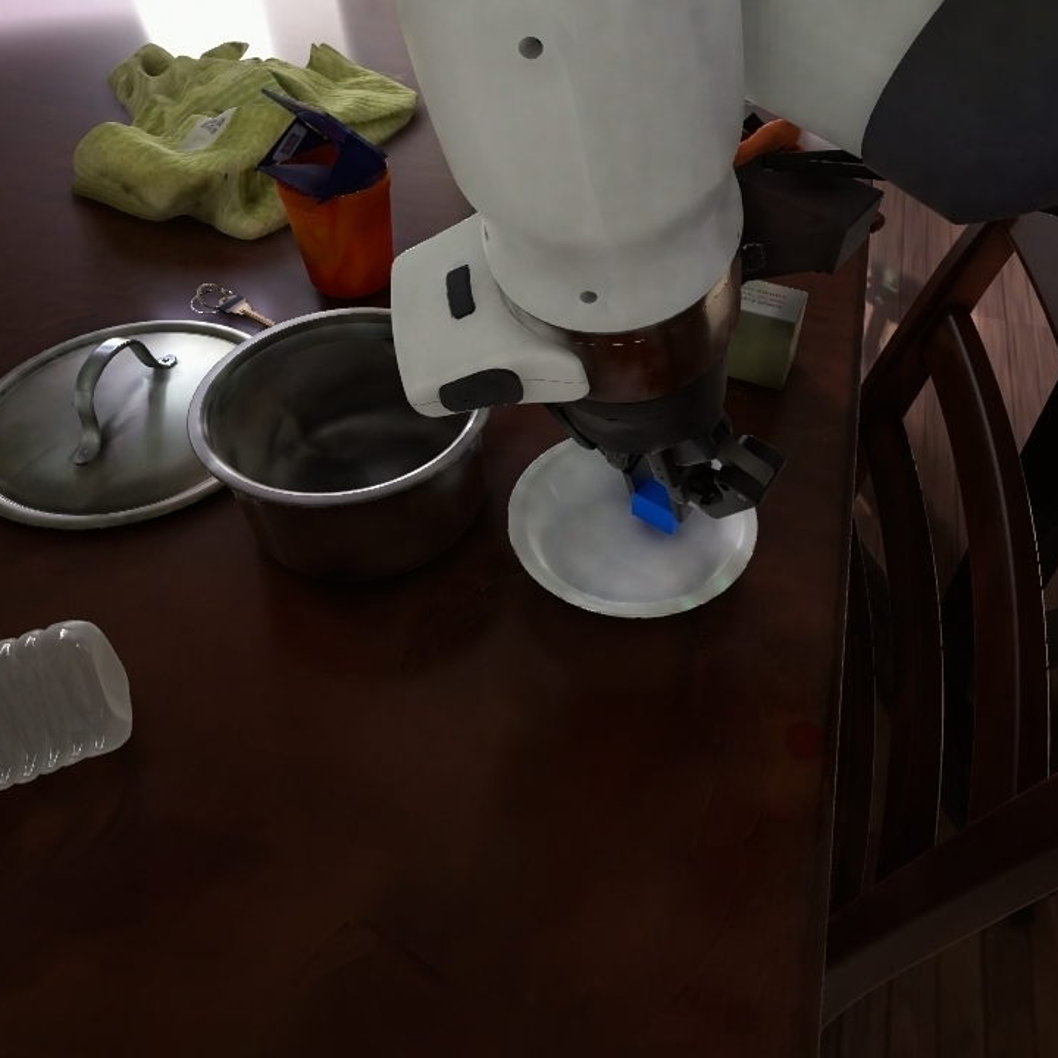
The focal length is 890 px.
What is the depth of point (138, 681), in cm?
44.6
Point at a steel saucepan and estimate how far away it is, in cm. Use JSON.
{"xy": [385, 488], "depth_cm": 43.0}
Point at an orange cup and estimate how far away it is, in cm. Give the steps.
Position in the image: (337, 241)
Edge pixels: (297, 240), (392, 224)
Apparent span = √((392 - 297)² + (240 - 224)²) = 96 px
Actual span ≈ 6.6 cm
Distance = focal length · actual span / apparent span = 890 · 6.6 / 96 = 61.2 cm
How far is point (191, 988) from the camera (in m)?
0.358
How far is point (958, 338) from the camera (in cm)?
57.3
